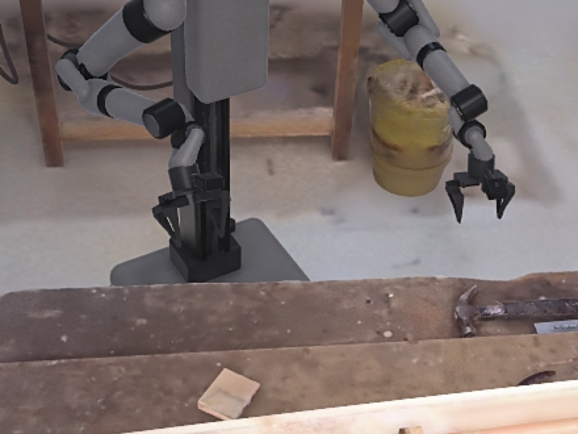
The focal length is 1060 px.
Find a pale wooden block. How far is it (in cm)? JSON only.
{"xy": [231, 397], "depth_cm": 175.7}
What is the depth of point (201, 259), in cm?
279.7
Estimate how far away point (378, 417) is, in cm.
165.3
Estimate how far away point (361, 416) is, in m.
1.64
